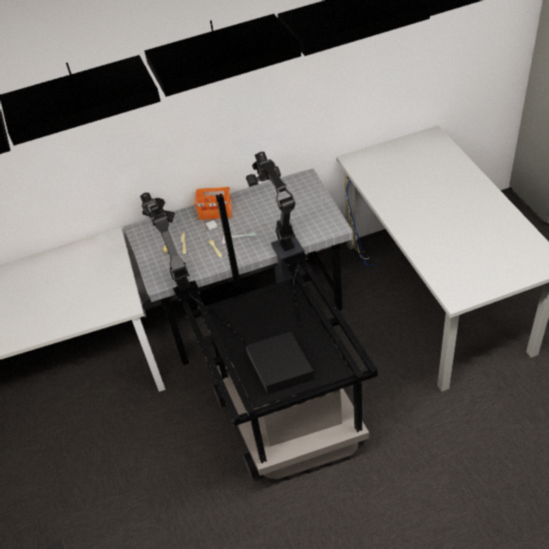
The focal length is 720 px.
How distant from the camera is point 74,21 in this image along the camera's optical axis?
3.317 meters

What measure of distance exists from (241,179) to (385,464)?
181.9cm

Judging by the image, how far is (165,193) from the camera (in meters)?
4.157

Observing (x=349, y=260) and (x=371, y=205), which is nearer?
(x=371, y=205)

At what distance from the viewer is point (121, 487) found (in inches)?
152.22

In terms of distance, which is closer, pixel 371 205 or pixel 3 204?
pixel 3 204

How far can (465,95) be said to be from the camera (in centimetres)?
445.5

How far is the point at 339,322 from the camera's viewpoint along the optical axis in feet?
11.688

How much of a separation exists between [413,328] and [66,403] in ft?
7.006

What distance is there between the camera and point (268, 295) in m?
3.757

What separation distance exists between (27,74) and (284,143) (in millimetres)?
1484

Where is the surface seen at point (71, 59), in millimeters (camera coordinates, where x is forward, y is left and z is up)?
(3432, 968, 1025)

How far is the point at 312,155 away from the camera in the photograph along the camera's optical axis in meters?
4.352

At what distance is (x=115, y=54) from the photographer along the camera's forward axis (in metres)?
3.491

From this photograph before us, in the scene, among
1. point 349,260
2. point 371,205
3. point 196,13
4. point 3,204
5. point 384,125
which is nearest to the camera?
point 196,13

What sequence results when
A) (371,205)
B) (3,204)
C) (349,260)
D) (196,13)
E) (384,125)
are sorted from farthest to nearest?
(349,260), (384,125), (371,205), (3,204), (196,13)

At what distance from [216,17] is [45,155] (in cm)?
112.7

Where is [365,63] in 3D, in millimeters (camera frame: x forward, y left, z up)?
(4034, -512, 1186)

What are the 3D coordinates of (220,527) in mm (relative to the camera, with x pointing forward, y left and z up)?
(3662, 277, -1286)

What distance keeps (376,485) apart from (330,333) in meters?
0.876

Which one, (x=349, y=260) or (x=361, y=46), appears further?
(x=349, y=260)

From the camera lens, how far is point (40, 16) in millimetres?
3249

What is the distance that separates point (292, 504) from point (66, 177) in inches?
82.52
